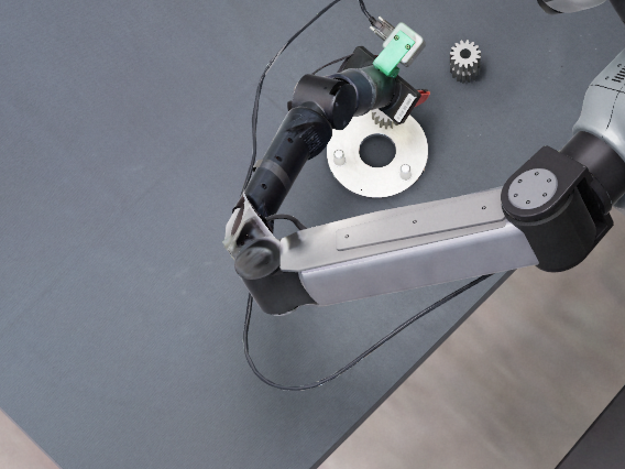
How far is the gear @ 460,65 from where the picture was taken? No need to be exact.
approx. 3.7 meters
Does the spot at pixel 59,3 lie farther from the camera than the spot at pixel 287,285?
yes
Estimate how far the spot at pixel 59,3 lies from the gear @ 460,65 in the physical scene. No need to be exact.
approx. 0.6 meters
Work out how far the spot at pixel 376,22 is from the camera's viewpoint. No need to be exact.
approx. 3.6 meters
